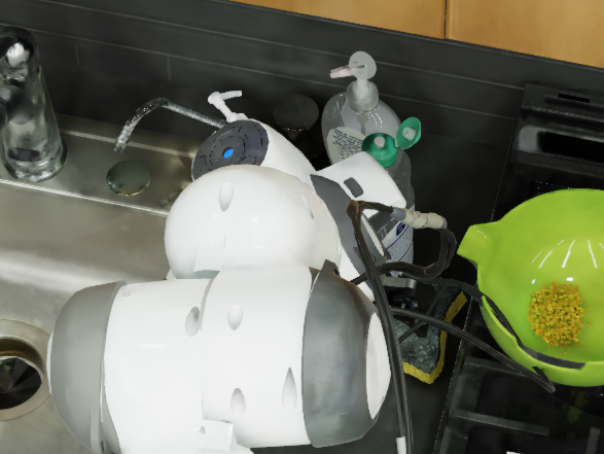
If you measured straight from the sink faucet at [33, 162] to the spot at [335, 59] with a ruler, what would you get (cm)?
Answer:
31 cm
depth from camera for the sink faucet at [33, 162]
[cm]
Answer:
237 cm
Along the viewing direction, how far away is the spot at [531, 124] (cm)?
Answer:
228 cm
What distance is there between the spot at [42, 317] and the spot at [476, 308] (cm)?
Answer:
50 cm
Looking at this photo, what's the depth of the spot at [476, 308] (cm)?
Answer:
219 cm
